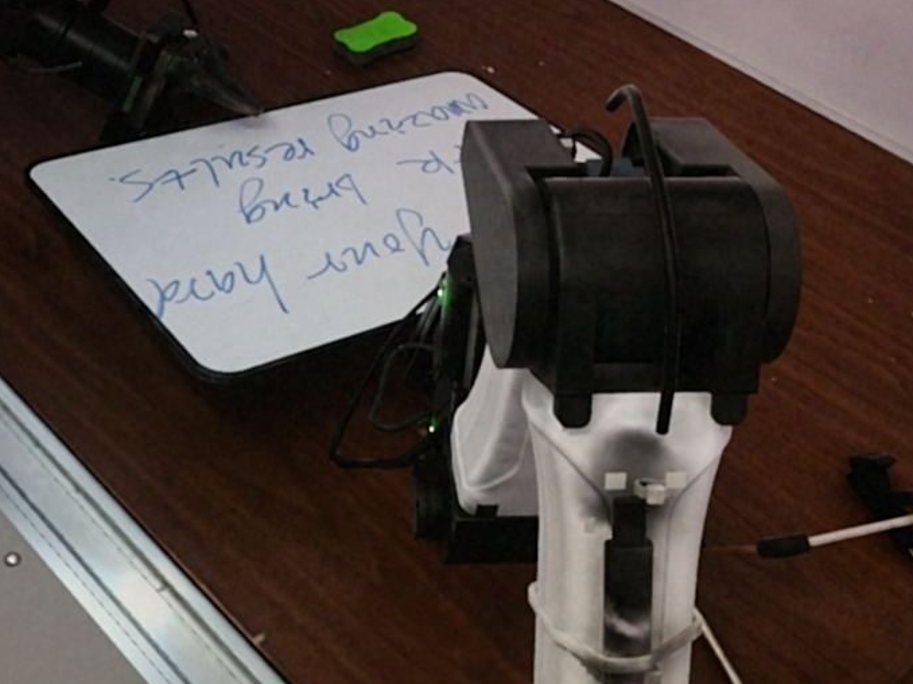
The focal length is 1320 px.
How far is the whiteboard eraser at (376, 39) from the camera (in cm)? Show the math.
Physical size: about 7.6 cm
Endpoints: (336, 55), (414, 25)
Size in the image = sqrt((414 - 336)^2 + (55 - 25)^2) = 84 px
Depth = focal length * physical size / size in the image = 1320 * 7.6 / 84 = 119.4 cm
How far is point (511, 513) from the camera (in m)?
0.626
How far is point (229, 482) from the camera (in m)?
0.825
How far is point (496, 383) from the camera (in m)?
0.573
